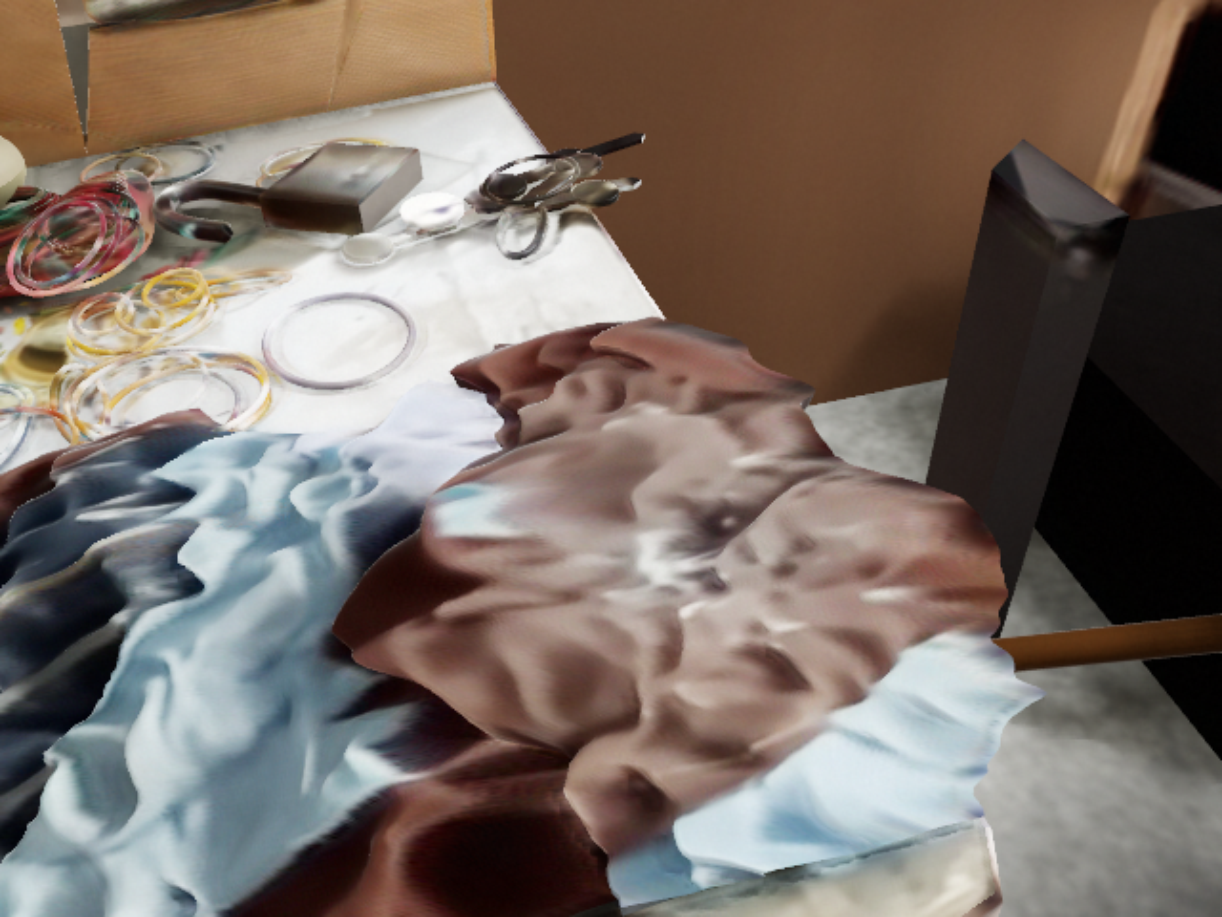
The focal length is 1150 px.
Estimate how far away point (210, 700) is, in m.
0.23
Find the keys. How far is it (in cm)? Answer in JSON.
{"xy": [560, 165], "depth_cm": 41.5}
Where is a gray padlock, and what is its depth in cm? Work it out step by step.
Location: (384, 178)
Edges: (154, 202), (418, 183)
Size in the image = √((418 − 154)² + (202 − 183)²) = 265 px
Actual size ≈ 9.1 cm
Distance = focal length × actual size / size in the image = 1150 × 9.1 / 265 = 39.5 cm
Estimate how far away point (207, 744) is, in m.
0.23
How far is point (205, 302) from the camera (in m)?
0.36
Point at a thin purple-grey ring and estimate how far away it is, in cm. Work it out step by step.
Location: (298, 379)
Edges: (262, 341), (415, 341)
Size in the image = 415 − 262 = 153 px
Actual size ≈ 4.7 cm
Distance = focal length × actual size / size in the image = 1150 × 4.7 / 153 = 35.3 cm
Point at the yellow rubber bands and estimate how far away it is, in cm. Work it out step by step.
Location: (77, 319)
Edges: (66, 342), (280, 271)
Size in the image = √((280 − 66)² + (342 − 271)²) = 225 px
Actual size ≈ 6.9 cm
Distance = focal length × actual size / size in the image = 1150 × 6.9 / 225 = 35.3 cm
